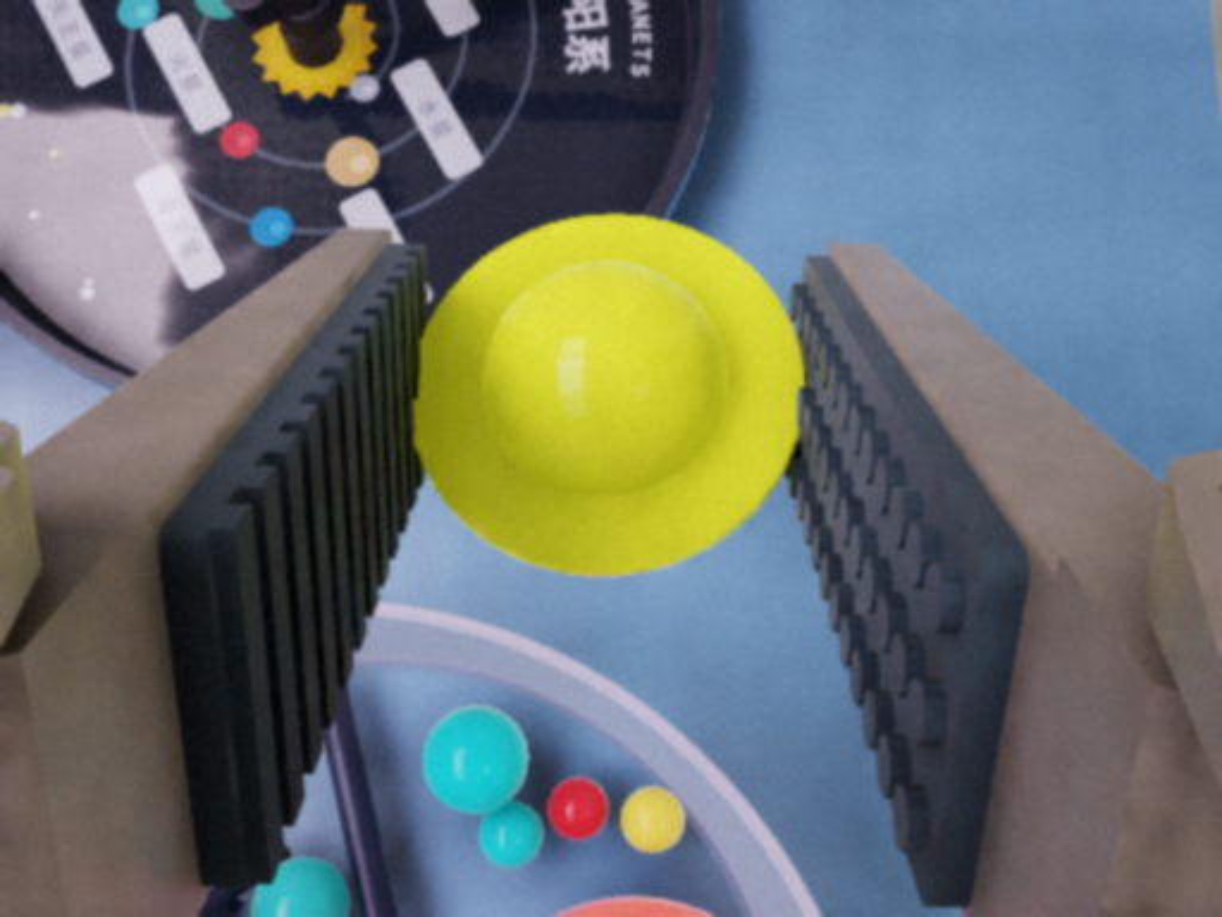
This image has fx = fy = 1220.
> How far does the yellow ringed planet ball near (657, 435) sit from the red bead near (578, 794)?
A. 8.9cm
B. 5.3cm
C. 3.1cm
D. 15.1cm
A
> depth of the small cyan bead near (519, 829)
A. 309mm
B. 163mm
B
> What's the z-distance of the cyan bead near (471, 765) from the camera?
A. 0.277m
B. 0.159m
B
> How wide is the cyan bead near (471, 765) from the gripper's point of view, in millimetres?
14mm
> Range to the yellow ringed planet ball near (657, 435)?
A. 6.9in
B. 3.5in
B
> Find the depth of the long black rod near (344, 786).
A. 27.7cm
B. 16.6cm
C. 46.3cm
B
